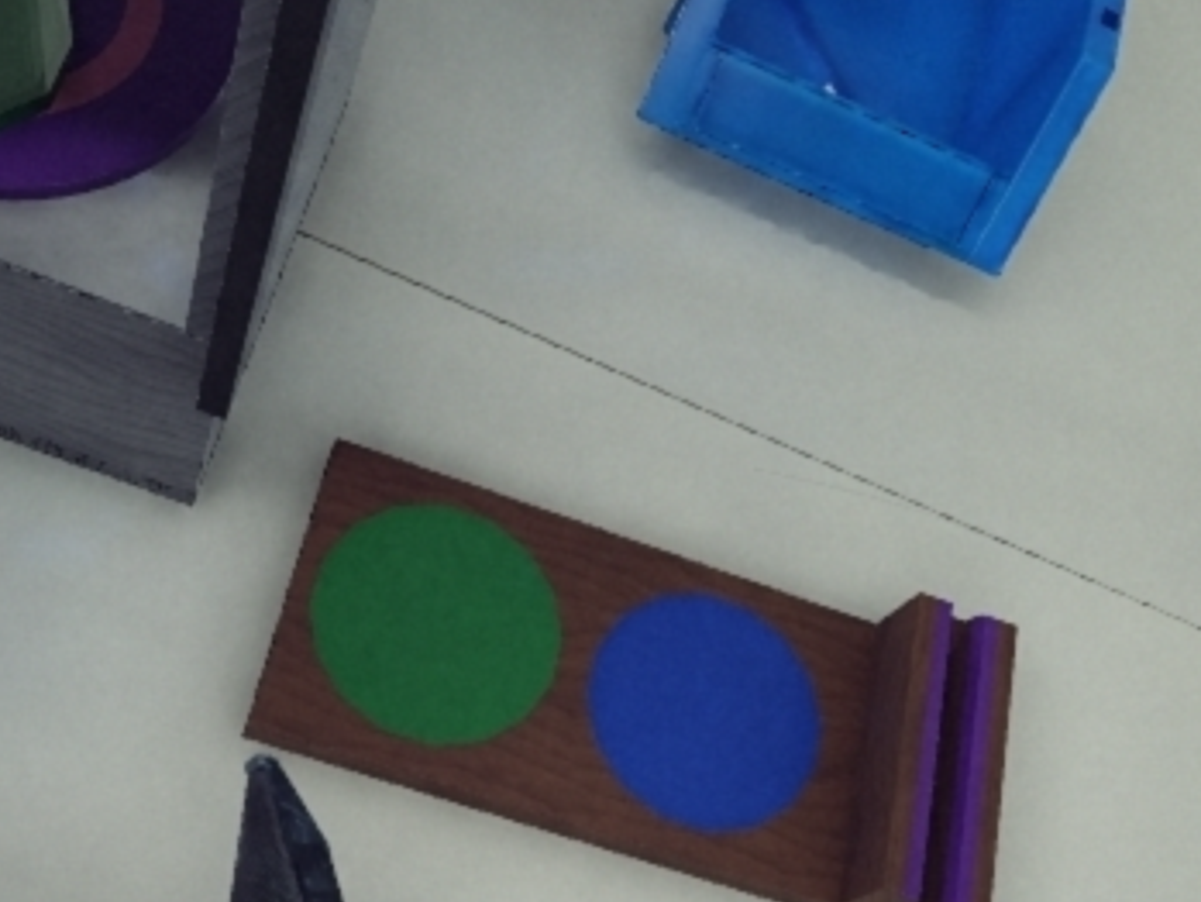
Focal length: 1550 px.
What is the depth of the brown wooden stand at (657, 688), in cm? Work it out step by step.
Actual size ~ 19.1 cm
Endpoints: (293, 576), (1001, 794)
Apparent size = sqrt((1001 - 293)**2 + (794 - 576)**2) = 741 px
Depth = focal length * actual size / apparent size = 1550 * 19.1 / 741 = 40.0 cm
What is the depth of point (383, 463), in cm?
41.4
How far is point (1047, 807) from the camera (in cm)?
44.9
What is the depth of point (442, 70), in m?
0.48
